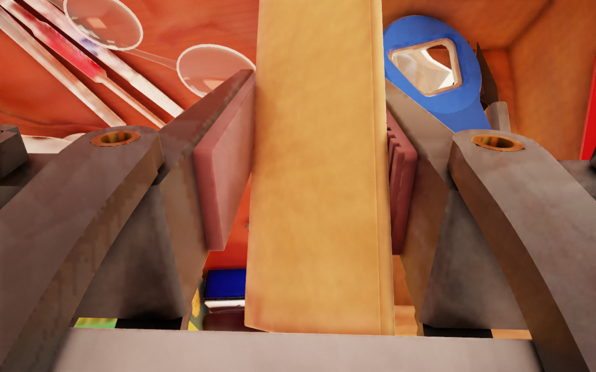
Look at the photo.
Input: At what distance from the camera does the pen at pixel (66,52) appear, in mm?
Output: ~215mm
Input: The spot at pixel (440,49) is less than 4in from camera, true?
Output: no
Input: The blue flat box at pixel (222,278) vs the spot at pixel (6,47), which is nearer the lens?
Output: the spot at pixel (6,47)
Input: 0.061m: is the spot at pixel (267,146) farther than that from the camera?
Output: yes
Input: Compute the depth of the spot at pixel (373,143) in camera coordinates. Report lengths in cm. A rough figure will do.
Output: ~7cm
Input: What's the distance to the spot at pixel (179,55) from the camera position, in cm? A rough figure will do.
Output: ~23cm
